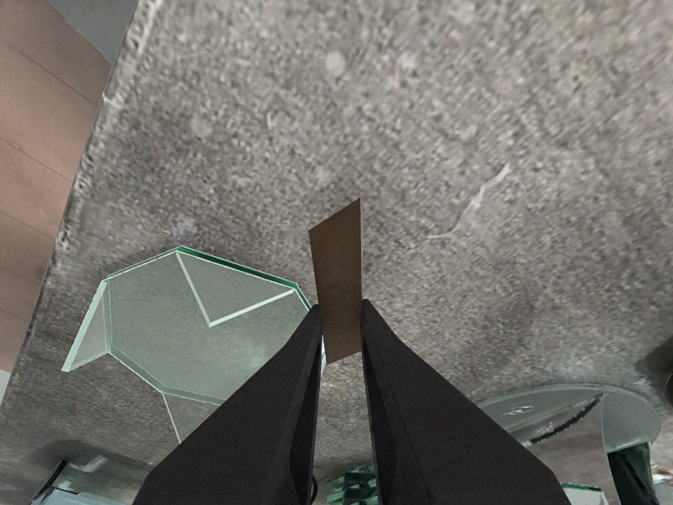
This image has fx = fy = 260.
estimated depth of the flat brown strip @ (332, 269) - 97 mm
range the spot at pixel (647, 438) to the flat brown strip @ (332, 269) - 343 mm
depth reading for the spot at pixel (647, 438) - 230 mm
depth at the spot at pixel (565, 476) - 189 mm
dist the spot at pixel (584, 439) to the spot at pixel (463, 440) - 246 mm
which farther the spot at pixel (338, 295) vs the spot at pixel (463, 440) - the spot at pixel (338, 295)
